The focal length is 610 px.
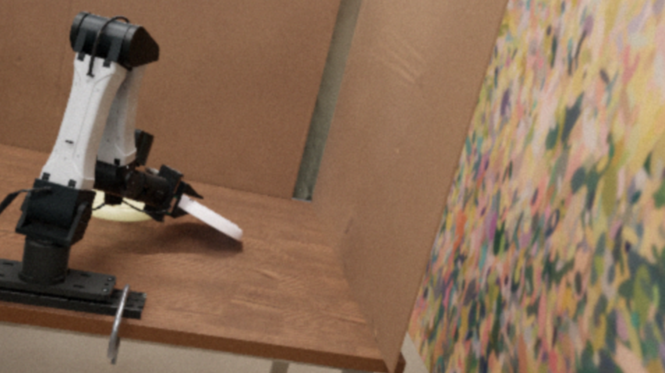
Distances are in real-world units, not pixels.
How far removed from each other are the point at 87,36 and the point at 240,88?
2.438 feet

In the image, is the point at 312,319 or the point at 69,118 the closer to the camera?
the point at 69,118

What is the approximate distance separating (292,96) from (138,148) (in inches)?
24.31

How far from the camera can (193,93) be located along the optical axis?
64.48 inches

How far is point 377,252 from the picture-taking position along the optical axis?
1.141 m

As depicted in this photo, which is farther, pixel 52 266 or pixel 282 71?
pixel 282 71

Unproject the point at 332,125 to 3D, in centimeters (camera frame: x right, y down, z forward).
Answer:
(0.1, -16.8, 170.0)

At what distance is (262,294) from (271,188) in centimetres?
63.7

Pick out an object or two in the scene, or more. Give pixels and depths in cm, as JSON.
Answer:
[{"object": "white plate", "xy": [213, 219], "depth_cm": 123.4}]

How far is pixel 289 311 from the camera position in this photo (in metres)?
1.099

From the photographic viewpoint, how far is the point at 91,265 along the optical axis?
3.563 feet

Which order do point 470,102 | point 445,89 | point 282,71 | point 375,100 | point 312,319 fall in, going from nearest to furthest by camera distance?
point 470,102 < point 445,89 < point 312,319 < point 375,100 < point 282,71

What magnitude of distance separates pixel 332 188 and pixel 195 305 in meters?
0.605

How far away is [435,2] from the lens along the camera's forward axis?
3.577 ft

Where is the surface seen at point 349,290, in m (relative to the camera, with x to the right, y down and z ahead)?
(0.035, 0.211, 1.251)

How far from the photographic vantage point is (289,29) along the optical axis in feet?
5.335

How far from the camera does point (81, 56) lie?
0.919 meters

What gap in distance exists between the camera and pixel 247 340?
38.23 inches
